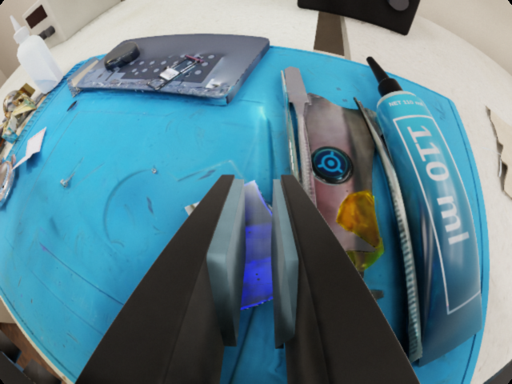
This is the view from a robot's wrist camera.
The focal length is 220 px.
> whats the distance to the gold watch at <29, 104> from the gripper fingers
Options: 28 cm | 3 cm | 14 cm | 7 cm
28 cm
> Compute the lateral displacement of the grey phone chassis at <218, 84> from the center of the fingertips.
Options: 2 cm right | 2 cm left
2 cm left
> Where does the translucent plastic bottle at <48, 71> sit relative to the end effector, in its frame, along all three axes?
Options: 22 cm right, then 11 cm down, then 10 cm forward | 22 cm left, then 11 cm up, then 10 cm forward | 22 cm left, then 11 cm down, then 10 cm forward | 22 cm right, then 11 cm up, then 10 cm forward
22 cm left, then 11 cm up, then 10 cm forward
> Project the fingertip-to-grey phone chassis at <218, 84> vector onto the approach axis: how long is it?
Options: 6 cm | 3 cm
6 cm
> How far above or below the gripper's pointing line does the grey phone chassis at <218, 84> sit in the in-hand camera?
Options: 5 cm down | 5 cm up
5 cm up
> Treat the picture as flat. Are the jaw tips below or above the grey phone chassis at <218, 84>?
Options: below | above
below
